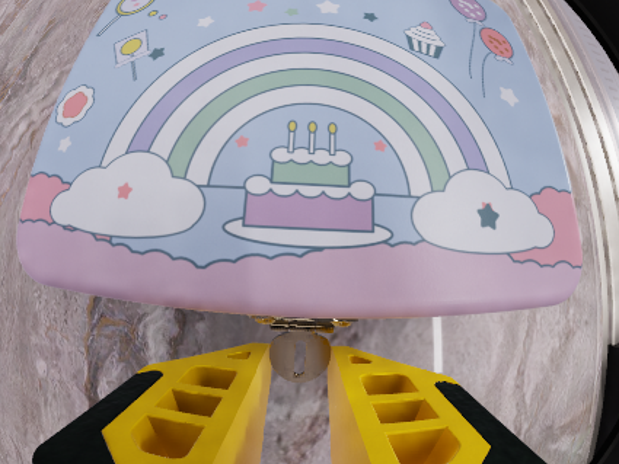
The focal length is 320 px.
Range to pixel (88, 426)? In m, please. 0.036
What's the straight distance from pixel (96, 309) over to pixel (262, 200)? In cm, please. 13.5
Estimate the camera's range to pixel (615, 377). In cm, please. 14.7
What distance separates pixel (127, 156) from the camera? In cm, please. 7.3
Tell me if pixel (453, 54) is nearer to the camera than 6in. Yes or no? yes
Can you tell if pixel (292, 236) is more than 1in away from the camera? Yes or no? yes
